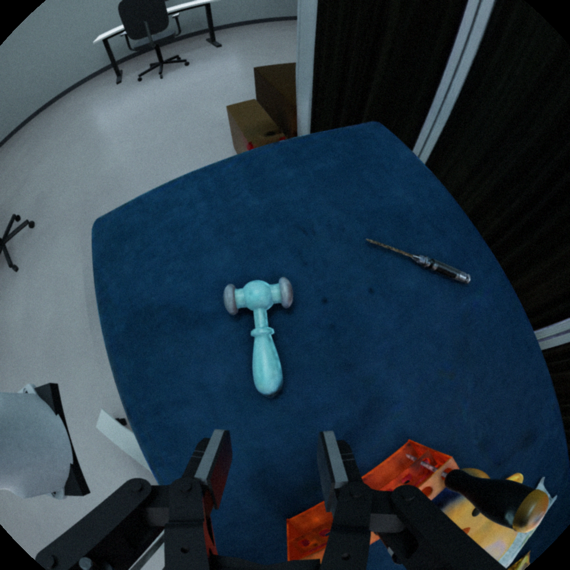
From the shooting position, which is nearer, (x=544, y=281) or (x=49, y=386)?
(x=49, y=386)

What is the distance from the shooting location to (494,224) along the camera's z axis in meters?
0.400

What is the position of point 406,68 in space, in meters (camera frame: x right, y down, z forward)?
(0.265, -0.474, 0.375)

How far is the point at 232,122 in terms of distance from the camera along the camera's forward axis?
1129 millimetres

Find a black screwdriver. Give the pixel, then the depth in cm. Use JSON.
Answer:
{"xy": [489, 490], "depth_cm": 8.9}

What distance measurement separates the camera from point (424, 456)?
0.192 m

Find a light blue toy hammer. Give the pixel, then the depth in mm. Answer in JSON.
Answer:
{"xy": [267, 358], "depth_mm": 251}

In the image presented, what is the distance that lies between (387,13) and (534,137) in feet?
1.314

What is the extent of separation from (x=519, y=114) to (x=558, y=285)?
31.9 centimetres

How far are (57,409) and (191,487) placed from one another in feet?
1.148

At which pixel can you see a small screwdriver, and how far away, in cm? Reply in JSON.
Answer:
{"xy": [434, 263], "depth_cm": 30.6}

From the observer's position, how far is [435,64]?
308 millimetres

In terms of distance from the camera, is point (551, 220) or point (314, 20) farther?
point (314, 20)

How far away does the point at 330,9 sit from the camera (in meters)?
0.395

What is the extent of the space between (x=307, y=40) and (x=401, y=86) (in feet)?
1.242

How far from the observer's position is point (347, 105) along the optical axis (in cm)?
62.3

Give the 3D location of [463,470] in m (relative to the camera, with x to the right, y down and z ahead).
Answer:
(0.208, 0.215, 0.190)

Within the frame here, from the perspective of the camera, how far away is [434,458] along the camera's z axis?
189 millimetres

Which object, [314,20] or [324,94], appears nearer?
[314,20]

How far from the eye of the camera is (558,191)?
22.9cm
